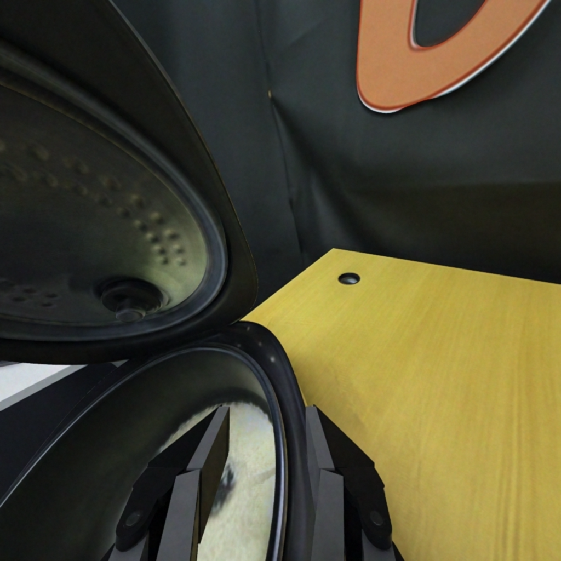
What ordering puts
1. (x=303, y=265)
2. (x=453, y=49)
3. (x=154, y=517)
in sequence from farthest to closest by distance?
(x=303, y=265)
(x=453, y=49)
(x=154, y=517)

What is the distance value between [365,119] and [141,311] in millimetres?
607

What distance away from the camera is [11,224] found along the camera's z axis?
0.100m

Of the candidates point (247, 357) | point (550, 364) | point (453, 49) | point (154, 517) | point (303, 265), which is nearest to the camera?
point (154, 517)

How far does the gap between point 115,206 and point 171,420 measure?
0.836 feet

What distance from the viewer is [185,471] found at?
67 millimetres

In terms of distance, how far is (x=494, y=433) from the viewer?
20.2 centimetres

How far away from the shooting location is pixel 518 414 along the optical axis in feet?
0.685

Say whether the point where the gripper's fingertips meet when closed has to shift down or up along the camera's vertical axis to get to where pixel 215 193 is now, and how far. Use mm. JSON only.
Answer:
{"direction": "up", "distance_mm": 138}

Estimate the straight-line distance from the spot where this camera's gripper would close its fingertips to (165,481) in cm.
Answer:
5.6

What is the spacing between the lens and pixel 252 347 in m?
0.190

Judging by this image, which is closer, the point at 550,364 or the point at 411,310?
the point at 550,364

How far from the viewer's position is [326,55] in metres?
0.437

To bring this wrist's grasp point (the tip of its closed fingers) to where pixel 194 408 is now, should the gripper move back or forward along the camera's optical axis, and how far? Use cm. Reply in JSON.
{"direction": "forward", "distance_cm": 13.0}

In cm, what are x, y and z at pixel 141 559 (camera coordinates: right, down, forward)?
(-3.8, 7.7, 4.8)

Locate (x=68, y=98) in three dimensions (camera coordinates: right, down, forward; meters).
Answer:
(-0.086, -0.074, 0.071)

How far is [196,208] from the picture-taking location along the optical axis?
0.384 feet

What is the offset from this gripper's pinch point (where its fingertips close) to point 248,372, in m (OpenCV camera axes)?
(-0.024, 0.006, 0.073)

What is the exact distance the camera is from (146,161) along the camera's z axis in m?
0.094

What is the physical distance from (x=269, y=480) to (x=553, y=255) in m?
0.610

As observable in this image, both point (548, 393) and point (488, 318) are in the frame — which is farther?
point (488, 318)

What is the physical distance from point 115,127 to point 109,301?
0.132 metres

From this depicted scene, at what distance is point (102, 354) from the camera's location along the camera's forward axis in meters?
0.188

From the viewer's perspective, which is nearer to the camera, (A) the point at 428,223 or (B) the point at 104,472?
(B) the point at 104,472

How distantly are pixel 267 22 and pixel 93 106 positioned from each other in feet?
2.583

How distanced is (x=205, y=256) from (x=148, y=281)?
0.057m

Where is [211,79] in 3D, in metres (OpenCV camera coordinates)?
(-0.237, -0.685, 0.597)
